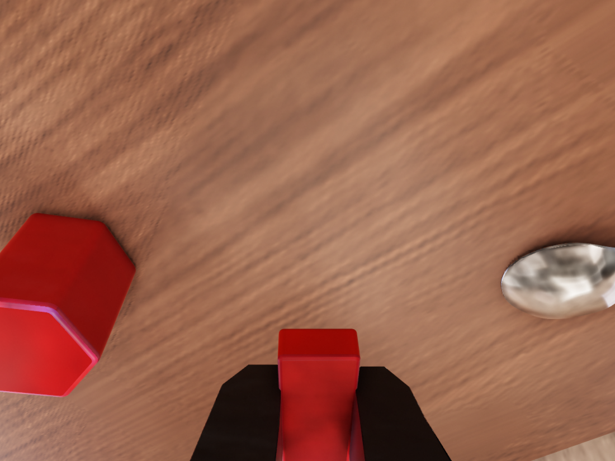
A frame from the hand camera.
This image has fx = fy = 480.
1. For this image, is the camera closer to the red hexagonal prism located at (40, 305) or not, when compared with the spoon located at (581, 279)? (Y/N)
Y
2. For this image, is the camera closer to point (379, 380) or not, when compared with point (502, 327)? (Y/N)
Y
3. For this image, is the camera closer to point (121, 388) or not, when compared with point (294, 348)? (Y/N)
N
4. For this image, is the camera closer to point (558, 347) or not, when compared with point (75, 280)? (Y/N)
N
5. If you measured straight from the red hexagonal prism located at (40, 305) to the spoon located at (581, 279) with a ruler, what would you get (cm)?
16.0
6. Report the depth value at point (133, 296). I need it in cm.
17.2
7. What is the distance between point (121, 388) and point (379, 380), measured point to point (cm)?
13.6
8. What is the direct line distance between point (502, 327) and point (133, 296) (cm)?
13.8
